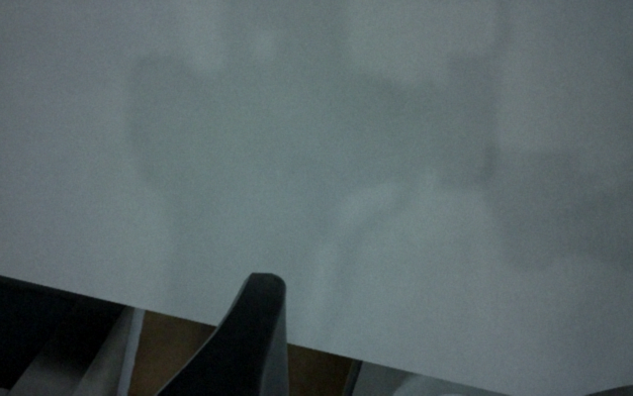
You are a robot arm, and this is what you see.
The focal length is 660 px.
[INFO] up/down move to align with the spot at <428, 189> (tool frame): 66 mm down
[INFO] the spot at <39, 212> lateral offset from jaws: 173 mm to the left
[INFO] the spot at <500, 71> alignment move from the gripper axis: 38 mm to the right and 12 mm down
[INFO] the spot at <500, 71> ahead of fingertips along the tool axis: 191 mm
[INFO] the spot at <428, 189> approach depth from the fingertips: 181 mm
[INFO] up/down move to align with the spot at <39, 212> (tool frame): 76 mm down
